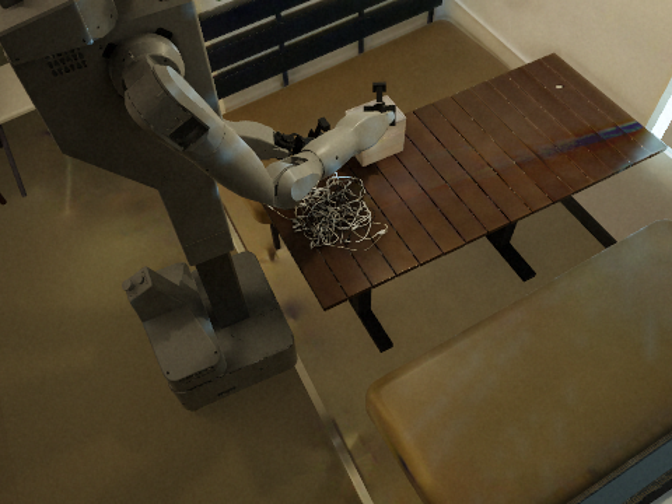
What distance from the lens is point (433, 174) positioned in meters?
2.05

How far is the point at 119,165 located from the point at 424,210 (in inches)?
38.73

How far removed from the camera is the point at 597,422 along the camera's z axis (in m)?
1.87

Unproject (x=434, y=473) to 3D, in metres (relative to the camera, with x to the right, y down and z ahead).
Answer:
(0.294, 0.663, 1.785)

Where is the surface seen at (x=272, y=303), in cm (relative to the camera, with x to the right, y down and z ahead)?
(-25.5, 20.4, 235.6)

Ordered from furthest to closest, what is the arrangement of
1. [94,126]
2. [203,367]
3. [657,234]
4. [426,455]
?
1. [657,234]
2. [203,367]
3. [426,455]
4. [94,126]

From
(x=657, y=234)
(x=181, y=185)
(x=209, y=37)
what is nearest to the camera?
(x=181, y=185)

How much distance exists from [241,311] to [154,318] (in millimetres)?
339

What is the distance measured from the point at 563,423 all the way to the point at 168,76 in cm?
153.1

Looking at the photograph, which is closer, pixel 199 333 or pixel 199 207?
pixel 199 207

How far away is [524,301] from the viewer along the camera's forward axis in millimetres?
2114

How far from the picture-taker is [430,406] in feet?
6.24

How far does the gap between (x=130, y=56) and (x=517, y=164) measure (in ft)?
4.50

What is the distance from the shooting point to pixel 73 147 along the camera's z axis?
4.373 ft

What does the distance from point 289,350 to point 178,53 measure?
1307 millimetres

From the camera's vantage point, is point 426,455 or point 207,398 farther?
point 207,398

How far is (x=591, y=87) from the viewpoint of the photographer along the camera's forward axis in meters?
2.27

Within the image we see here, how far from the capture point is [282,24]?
2.56 m

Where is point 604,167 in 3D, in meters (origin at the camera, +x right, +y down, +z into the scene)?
(0.906, -0.287, 2.048)

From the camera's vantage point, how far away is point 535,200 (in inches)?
77.82

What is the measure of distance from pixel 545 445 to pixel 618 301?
60.6 cm

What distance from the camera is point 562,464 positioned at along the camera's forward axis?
70.72 inches

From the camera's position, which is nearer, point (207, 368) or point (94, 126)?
point (94, 126)
